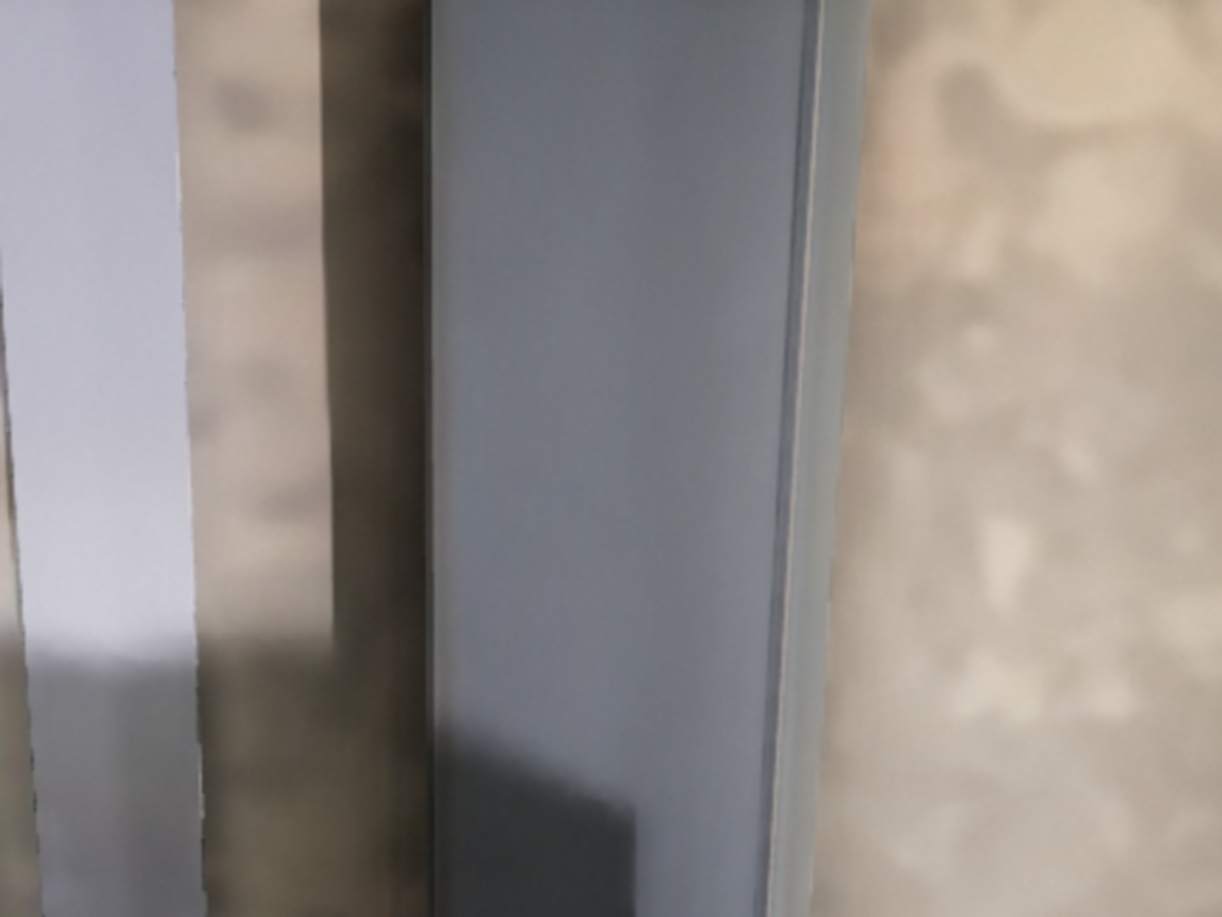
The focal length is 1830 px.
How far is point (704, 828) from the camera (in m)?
0.195
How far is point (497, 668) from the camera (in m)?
0.191
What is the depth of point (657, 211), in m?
0.176
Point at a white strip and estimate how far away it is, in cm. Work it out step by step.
Location: (121, 236)
Endpoints: (17, 553), (193, 544)
Size in the image = √((193 - 17)² + (553 - 544)²) = 176 px
Physical size ≈ 2.0 cm
Distance from the camera = focal length · physical size / size in the image = 1830 · 2.0 / 176 = 20.8 cm
